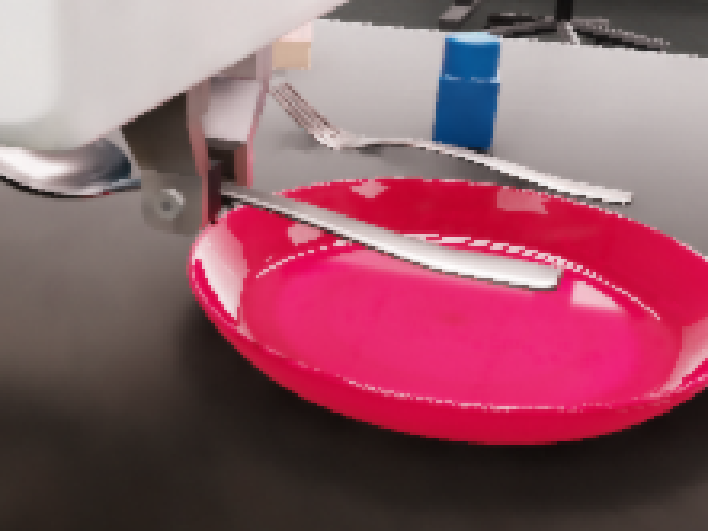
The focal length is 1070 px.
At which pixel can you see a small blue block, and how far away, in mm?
(459, 91), 567 mm

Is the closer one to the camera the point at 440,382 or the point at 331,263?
the point at 440,382

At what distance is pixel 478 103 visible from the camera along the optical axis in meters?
0.568

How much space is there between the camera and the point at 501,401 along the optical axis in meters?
0.331

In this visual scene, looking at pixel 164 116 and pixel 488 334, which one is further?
pixel 488 334

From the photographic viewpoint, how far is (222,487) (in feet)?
0.931

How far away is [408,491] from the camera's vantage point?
0.951 ft

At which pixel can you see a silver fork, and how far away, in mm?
(344, 139), 571 mm

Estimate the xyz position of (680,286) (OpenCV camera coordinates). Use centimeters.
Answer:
(11.6, 0.7, 39.6)

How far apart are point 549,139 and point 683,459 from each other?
0.314 m

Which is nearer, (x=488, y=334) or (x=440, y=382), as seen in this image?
(x=440, y=382)

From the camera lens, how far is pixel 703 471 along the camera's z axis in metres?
0.311

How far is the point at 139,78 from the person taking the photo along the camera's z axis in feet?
0.712

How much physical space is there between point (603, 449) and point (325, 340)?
0.095 meters

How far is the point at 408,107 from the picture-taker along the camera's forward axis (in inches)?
25.53

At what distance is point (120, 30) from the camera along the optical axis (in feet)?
0.677

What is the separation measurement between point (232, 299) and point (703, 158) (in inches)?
12.56

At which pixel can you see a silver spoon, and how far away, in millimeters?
(395, 247), 283 millimeters

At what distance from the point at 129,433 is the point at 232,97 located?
10.2 centimetres

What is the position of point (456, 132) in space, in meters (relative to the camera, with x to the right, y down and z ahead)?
(0.054, -0.071, 0.576)
